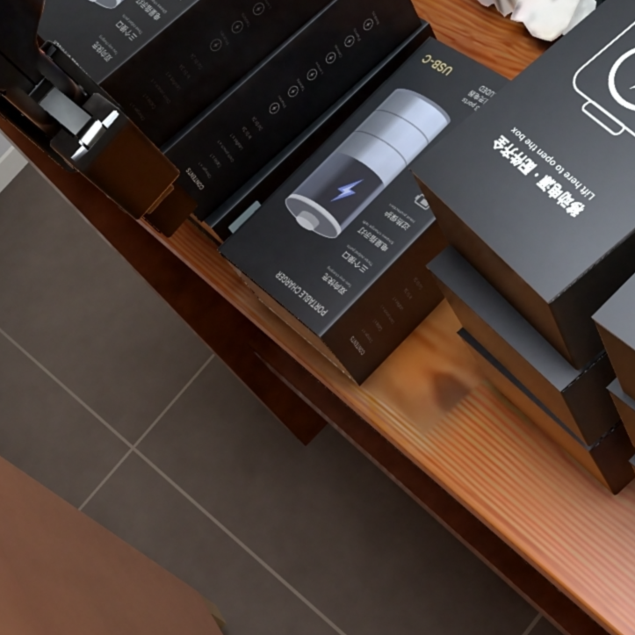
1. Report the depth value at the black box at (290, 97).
approx. 0.71m
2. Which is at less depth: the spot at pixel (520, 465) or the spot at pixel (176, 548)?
the spot at pixel (520, 465)
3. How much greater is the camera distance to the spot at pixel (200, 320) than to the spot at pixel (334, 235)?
approx. 0.63m
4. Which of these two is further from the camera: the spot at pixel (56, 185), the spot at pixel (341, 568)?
the spot at pixel (341, 568)
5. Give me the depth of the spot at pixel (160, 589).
approx. 1.31m
